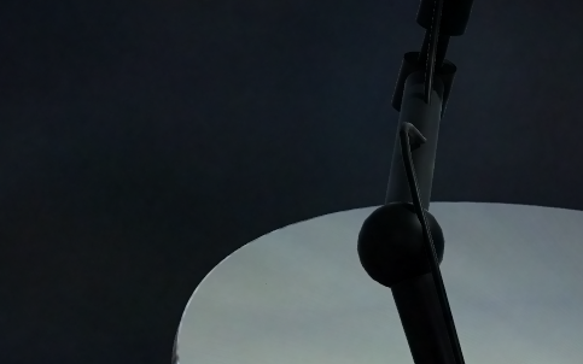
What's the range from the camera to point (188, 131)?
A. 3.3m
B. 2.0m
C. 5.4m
A.

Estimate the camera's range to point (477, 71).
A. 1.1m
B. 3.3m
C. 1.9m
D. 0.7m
B.

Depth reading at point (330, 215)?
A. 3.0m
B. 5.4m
A.

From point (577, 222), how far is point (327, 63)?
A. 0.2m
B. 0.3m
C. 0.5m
B.

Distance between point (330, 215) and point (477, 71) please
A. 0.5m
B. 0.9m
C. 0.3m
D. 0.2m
C.

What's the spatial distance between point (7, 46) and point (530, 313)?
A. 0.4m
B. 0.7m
B.

